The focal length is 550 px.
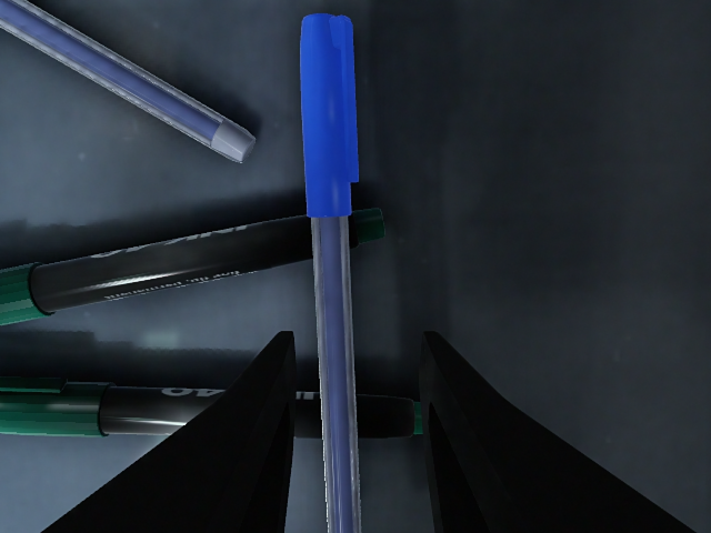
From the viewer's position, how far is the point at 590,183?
0.481ft

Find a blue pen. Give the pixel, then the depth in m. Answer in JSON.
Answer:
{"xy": [340, 445], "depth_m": 0.136}

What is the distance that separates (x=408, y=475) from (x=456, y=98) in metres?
0.10

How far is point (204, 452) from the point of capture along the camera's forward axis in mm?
67

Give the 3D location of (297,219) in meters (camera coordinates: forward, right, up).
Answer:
(0.138, -0.015, 0.012)

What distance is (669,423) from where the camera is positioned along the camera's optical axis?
0.16 m

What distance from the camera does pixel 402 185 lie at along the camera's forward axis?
0.479 ft

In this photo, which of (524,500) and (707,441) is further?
(707,441)

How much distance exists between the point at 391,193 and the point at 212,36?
2.37 inches

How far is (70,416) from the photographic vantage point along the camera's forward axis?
140 millimetres

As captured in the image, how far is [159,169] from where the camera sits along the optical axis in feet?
0.47

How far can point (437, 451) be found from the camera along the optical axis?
103 millimetres

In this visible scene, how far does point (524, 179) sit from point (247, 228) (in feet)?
0.24

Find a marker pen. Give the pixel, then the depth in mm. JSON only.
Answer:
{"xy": [222, 262], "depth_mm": 136}

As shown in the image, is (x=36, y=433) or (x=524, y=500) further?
(x=36, y=433)

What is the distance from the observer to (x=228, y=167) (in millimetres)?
145

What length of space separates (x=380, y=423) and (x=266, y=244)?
0.06 m

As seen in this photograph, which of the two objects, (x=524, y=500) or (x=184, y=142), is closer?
(x=524, y=500)

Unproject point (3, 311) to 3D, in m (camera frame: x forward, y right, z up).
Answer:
(0.136, -0.086, -0.011)
